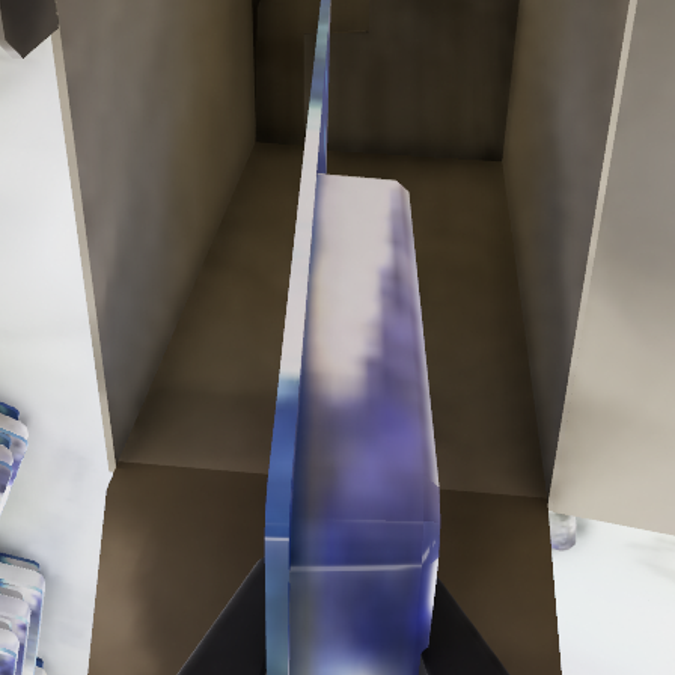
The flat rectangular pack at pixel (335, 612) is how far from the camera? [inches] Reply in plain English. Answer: Measured from the camera, the flat rectangular pack at pixel (335, 612) is 3.3 in away.
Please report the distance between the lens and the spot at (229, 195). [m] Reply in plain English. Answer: The depth of the spot at (229, 195) is 0.290 m.
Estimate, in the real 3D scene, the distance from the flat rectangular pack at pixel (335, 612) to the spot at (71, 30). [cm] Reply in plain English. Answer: The Euclidean distance from the flat rectangular pack at pixel (335, 612) to the spot at (71, 30) measures 10.5 cm.
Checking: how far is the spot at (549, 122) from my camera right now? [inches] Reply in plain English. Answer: Looking through the camera, the spot at (549, 122) is about 8.4 in away.
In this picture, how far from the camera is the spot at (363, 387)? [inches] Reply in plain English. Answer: The depth of the spot at (363, 387) is 3.6 in.
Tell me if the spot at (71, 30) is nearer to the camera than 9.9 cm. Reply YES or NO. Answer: NO
